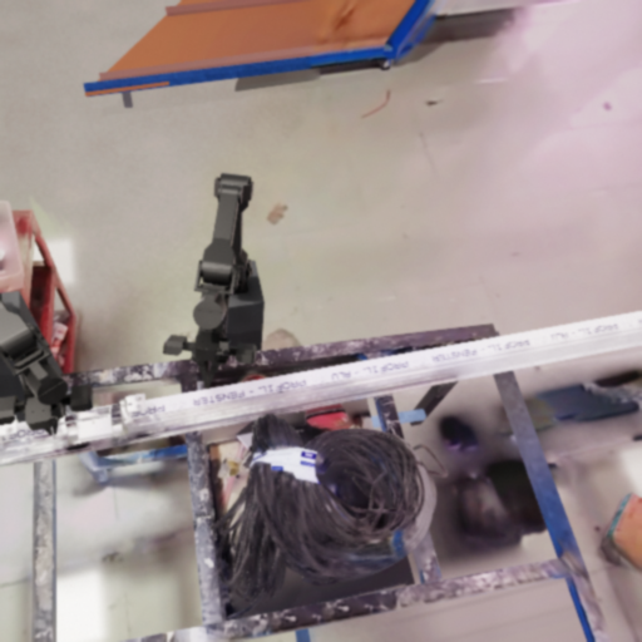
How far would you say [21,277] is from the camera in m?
1.857

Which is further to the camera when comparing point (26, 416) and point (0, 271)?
point (0, 271)

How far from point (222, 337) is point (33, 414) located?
0.392 meters

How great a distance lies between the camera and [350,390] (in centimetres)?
165.3

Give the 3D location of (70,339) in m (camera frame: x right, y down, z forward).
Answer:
(-0.915, 0.067, 2.440)

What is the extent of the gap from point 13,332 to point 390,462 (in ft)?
2.853

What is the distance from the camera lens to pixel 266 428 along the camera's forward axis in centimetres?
152.7

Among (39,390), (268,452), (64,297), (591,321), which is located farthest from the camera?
(64,297)

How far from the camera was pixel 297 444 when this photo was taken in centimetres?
152.5

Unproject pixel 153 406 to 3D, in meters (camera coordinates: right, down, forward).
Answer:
(-0.384, 0.197, 1.530)

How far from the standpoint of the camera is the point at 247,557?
1.411 metres

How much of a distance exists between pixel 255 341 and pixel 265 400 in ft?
1.381

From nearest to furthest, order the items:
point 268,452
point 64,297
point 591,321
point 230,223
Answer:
point 230,223 < point 268,452 < point 591,321 < point 64,297

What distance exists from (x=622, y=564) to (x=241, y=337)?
1565mm

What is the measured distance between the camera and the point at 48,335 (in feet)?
6.872

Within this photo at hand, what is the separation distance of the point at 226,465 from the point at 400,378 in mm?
483

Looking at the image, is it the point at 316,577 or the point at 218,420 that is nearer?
the point at 316,577

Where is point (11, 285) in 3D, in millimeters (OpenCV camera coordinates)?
(-864, -100, 1865)

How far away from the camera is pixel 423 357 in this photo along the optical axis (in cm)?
166.9

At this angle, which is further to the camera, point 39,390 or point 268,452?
point 268,452

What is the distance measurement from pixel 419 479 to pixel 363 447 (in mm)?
149

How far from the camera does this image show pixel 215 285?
131.7 cm

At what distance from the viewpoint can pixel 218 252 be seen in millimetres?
1340
